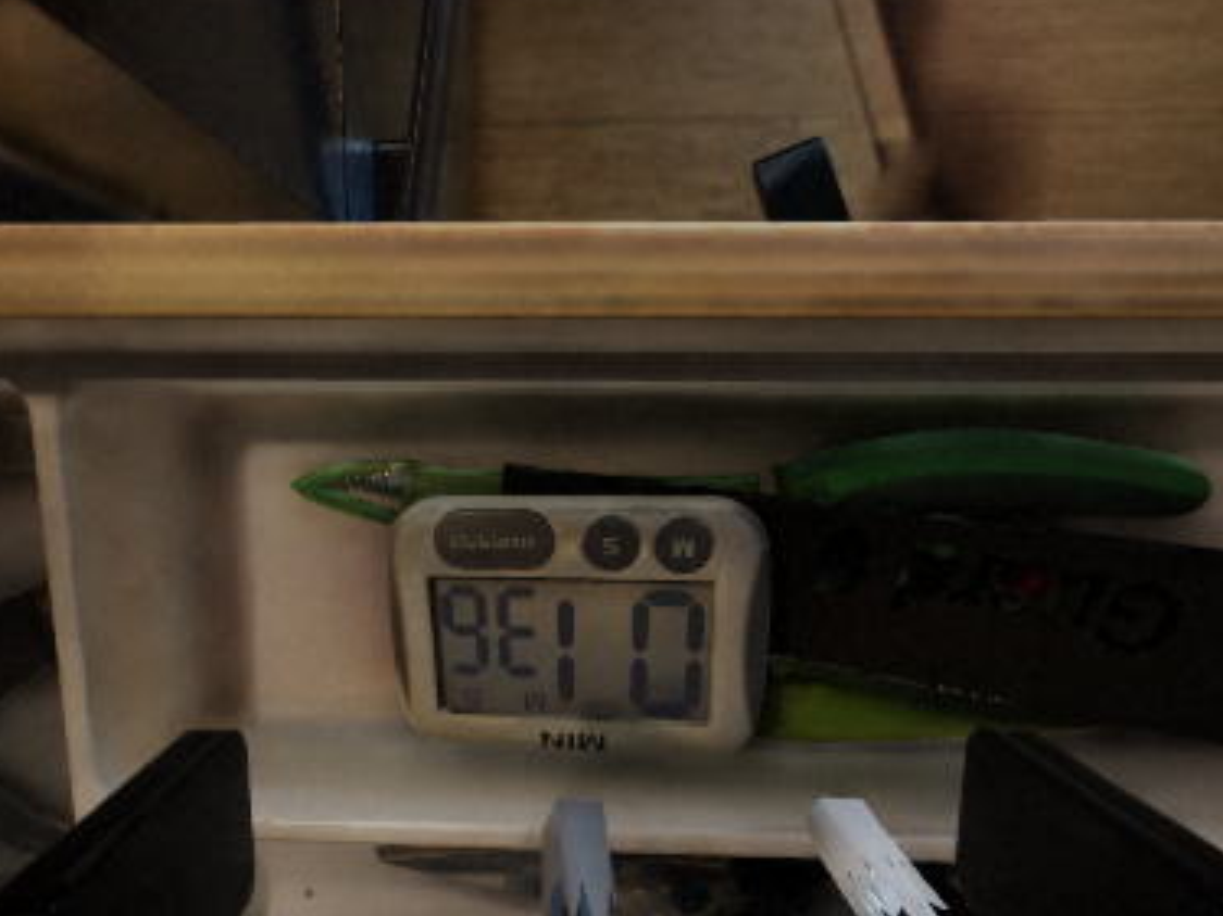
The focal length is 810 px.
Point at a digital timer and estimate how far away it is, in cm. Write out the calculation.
Pixel: (640, 624)
Edge pixels: (392, 625), (769, 625)
Span in pixels = 769 - 392 = 377 px
True span ≈ 8.4 cm
Depth = focal length · true span / span in pixels = 810 · 8.4 / 377 = 18.0 cm
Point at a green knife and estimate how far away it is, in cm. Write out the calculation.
Pixel: (901, 467)
Edge pixels: (772, 477), (1206, 477)
Span in pixels = 1206 - 772 = 434 px
True span ≈ 9.5 cm
Depth = focal length · true span / span in pixels = 810 · 9.5 / 434 = 17.7 cm
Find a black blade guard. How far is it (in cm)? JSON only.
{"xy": [999, 640], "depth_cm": 18.2}
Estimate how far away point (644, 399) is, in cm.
18.9
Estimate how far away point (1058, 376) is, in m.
0.145
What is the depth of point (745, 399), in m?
0.188
